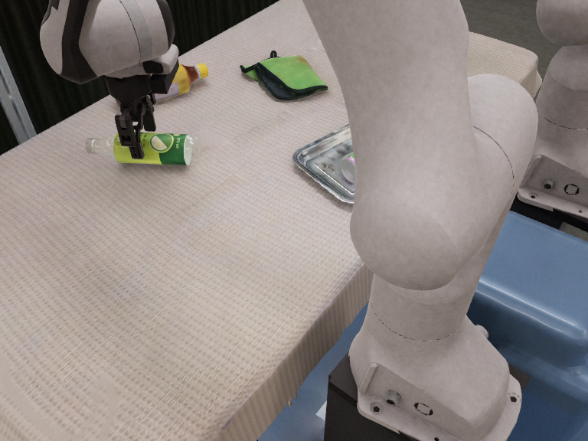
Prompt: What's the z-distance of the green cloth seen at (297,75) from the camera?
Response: 1214 mm

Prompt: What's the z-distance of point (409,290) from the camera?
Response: 547 mm

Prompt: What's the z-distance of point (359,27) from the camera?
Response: 394 mm

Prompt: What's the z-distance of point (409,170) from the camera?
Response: 407 mm

